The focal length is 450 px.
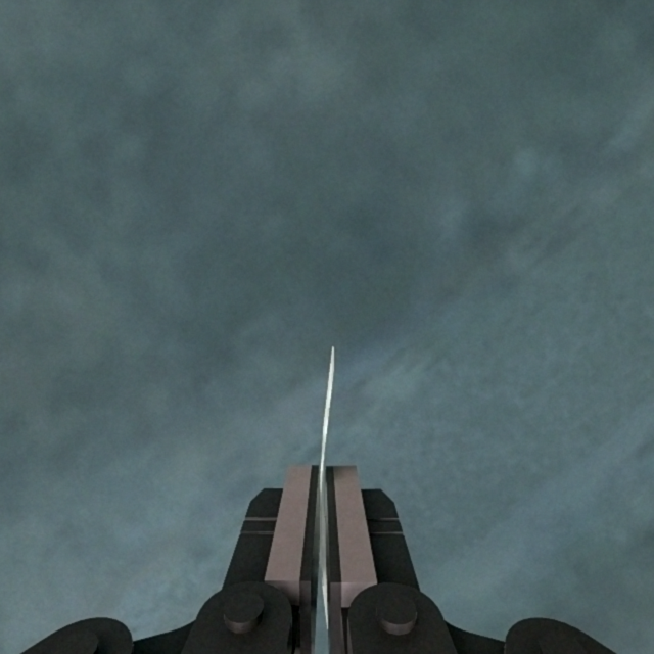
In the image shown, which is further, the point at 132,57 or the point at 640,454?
the point at 640,454

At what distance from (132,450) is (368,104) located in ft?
0.46

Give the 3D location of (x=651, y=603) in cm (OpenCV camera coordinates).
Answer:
(12.3, 10.5, 17.0)

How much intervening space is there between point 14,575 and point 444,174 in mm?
207

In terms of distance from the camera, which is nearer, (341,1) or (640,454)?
(341,1)

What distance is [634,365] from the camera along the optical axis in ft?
0.50

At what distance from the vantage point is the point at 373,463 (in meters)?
0.16

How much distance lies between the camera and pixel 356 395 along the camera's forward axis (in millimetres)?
154

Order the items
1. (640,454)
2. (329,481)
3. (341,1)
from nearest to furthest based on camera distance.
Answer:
(329,481) → (341,1) → (640,454)

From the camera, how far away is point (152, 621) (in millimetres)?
168

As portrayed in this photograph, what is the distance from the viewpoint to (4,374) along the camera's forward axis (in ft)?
0.49

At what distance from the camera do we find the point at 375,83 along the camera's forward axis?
0.14 m

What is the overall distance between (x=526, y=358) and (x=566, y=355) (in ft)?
0.04

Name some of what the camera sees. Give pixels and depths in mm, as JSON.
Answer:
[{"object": "pale curved strip", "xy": [323, 575], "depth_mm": 93}]

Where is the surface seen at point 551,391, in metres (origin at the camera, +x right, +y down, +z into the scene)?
(0.078, 0.022, 0.155)

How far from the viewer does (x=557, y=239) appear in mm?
146

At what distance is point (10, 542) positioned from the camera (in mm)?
162

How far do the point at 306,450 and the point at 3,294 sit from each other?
0.11 metres
